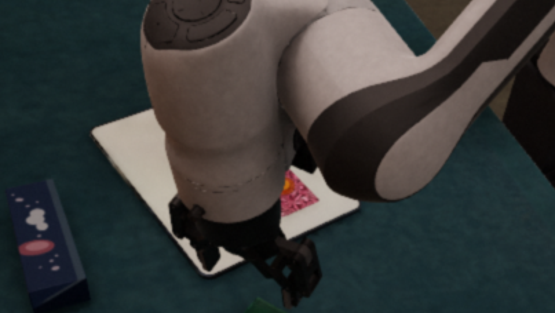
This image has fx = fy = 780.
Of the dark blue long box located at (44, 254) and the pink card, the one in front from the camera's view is the dark blue long box.
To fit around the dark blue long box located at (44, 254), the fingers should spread 0.05 m.
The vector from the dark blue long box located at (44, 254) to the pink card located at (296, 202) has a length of 0.30 m.
